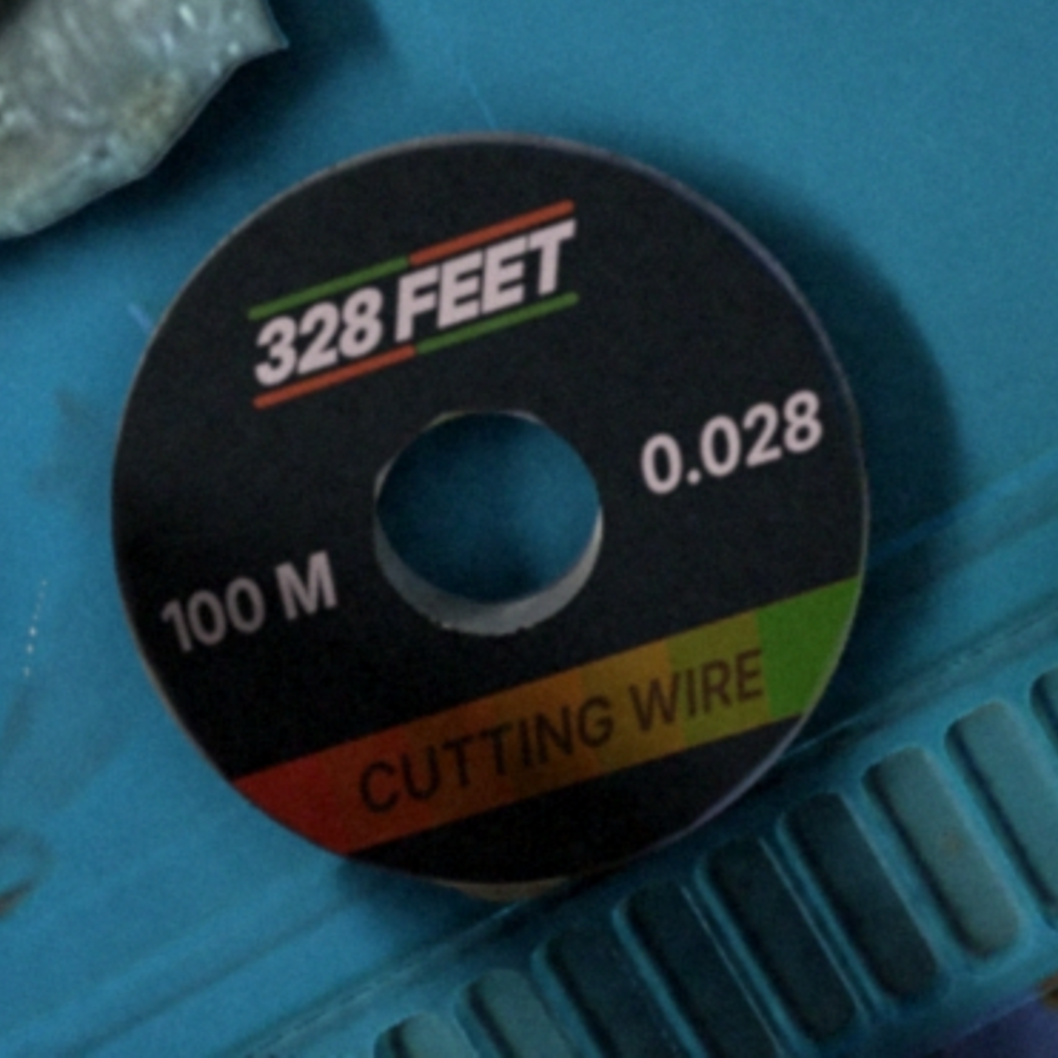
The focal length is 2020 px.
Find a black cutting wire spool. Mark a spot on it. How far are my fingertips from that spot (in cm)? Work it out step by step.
Where the fingertips would meet: pixel (559, 463), depth ≈ 11.7 cm
Black cutting wire spool: pixel (722, 443), depth ≈ 12.9 cm
Ahead = object depth - fingertip depth = 12.9 - 11.7 = 1.2 cm
Right of the fingertips ≈ 1.1 cm
Down from the fingertips ≈ -0.1 cm
Straight-line distance = sqrt(ahead^2 + right^2 + down^2) = sqrt(1.2^2 + 1.1^2 + (-0.1)^2) = 1.6 cm
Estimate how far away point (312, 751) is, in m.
0.132
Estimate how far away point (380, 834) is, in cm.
13.3
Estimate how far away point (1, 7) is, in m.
0.127
